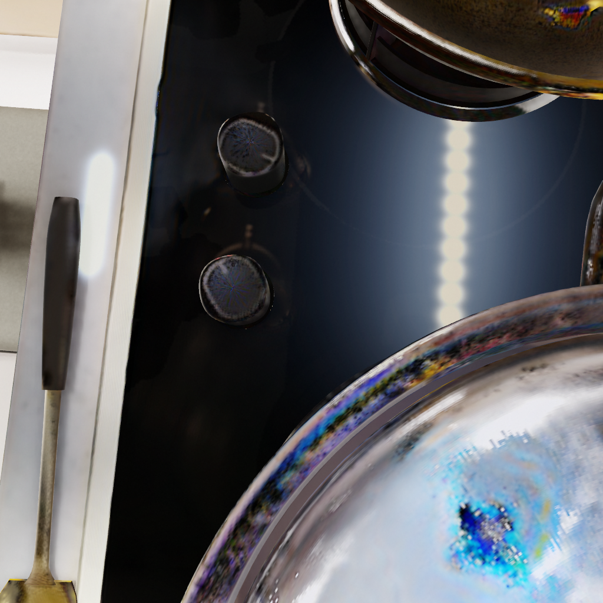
camera depth of the stove knob at <259, 134>: 0.33 meters.
pixel <330, 256> depth from viewpoint: 0.37 meters.
range pixel <341, 218> to the stove knob at <259, 134>: 0.08 meters.
the spatula at <23, 589> depth: 0.35 meters.
depth order pixel <311, 504> vs pixel <131, 366> - farther: Pixel <131, 366>.
pixel <560, 128> camera range: 0.38 meters.
viewer distance to pixel <318, 423>: 0.15 meters.
pixel <335, 439> range from camera: 0.15 meters.
